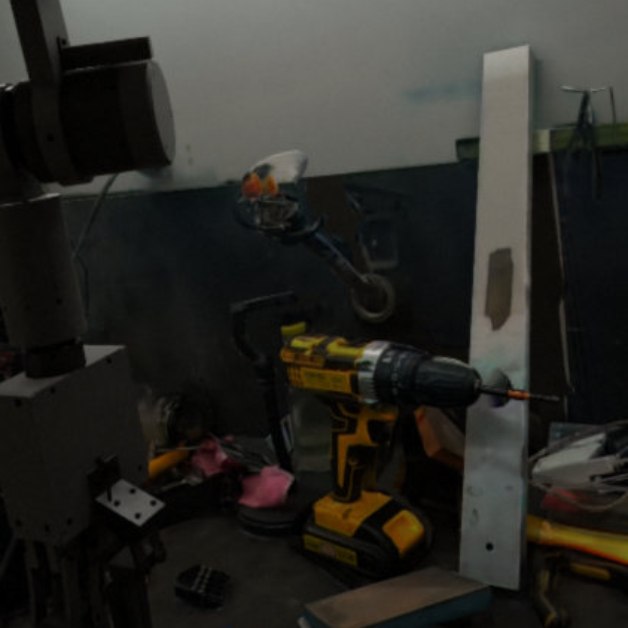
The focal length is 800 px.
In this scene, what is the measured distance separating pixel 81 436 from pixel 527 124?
48.5cm

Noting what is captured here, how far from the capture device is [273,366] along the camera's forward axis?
2.626 feet

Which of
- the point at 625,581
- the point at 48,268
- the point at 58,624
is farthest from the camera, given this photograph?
the point at 625,581

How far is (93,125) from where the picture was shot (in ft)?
1.365

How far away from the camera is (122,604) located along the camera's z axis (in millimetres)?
541

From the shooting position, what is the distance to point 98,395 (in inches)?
19.22

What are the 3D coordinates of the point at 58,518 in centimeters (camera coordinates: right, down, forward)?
(-14.8, 11.8, 45.6)

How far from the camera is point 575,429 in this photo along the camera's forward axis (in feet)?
2.723

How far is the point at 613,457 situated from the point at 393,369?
25.2 cm

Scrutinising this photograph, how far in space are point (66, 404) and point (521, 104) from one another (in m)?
0.494

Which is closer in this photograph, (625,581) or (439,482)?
(625,581)

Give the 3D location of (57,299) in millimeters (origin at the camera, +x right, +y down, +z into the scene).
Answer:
(-149, -8, 454)

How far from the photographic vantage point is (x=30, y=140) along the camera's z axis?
16.46 inches

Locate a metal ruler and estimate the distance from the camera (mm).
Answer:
(500,359), 701 mm

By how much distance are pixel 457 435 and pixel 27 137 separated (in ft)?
1.689

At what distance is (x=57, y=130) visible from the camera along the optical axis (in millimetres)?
413

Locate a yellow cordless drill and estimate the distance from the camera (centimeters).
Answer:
[372,540], 70.9 centimeters

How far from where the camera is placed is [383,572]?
70.2cm

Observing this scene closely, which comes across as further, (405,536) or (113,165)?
(405,536)
